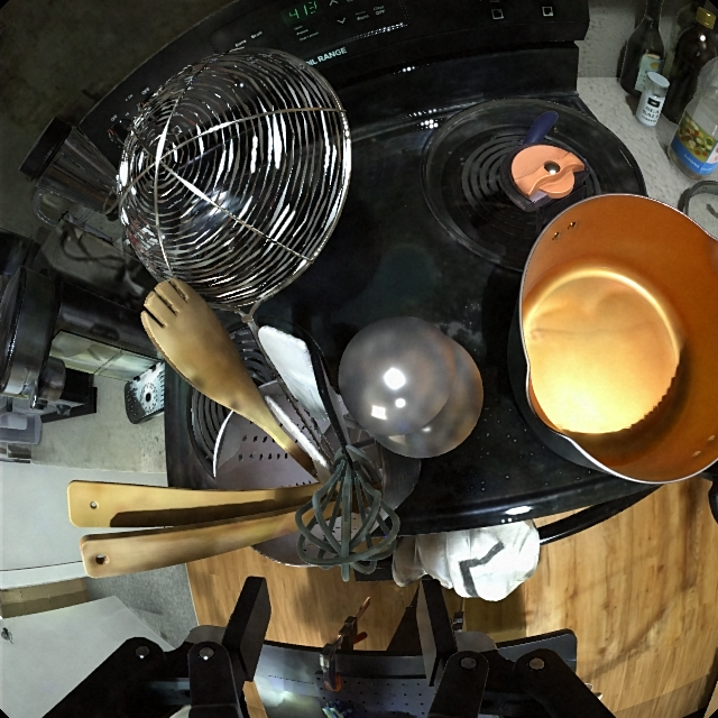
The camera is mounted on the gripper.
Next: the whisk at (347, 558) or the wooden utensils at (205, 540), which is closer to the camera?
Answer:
Weighing the whisk at (347, 558) against the wooden utensils at (205, 540) for camera distance, the nearer is the whisk.
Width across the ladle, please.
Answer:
A grasp on the ladle requires a jaw opening of about 59 mm.
